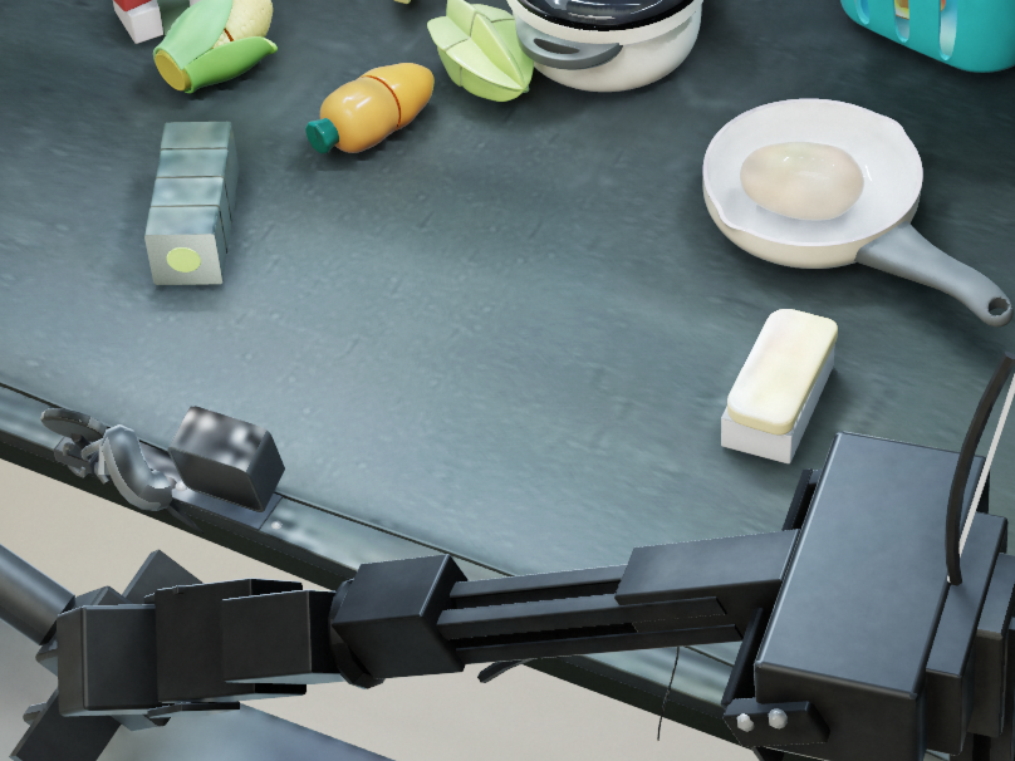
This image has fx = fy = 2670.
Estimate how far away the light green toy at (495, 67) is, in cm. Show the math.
Physical span ≈ 4.9 cm
Edge pixels: (473, 22), (511, 99)
Apparent span = √((511 − 473)² + (99 − 22)²) = 86 px
Depth = focal length × physical span / apparent span = 2670 × 4.9 / 86 = 152.1 cm
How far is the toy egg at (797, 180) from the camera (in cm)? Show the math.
Physical span ≈ 6.6 cm
Edge pixels: (739, 180), (864, 180)
Apparent span = 864 − 739 = 125 px
Depth = focal length × physical span / apparent span = 2670 × 6.6 / 125 = 141.0 cm
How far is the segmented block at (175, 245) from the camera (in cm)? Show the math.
Physical span ≈ 4.3 cm
Edge pixels: (147, 246), (224, 244)
Apparent span = √((224 − 147)² + (246 − 244)²) = 77 px
Depth = focal length × physical span / apparent span = 2670 × 4.3 / 77 = 149.1 cm
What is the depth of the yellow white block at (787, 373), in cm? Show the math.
Physical span ≈ 3.6 cm
Edge pixels: (749, 354), (813, 386)
Apparent span = √((813 − 749)² + (386 − 354)²) = 72 px
Depth = focal length × physical span / apparent span = 2670 × 3.6 / 72 = 133.5 cm
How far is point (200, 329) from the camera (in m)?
1.414
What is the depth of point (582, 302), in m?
1.409
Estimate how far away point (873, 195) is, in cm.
144.4
